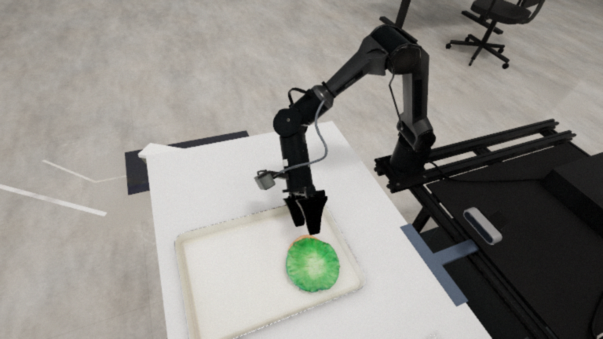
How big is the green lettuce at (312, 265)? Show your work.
Actual size ≈ 11.6 cm
Edges: (285, 260), (339, 270)
Size in the image = √((339 - 285)² + (270 - 260)²) = 55 px
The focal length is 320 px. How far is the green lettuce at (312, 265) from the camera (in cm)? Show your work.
Depth = focal length × actual size / size in the image = 320 × 11.6 / 55 = 67.5 cm
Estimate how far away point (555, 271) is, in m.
0.786
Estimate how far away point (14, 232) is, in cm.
148.3
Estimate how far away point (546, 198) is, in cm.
95.9
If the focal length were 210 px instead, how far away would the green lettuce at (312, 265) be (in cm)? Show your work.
Depth = focal length × actual size / size in the image = 210 × 11.6 / 55 = 44.3 cm
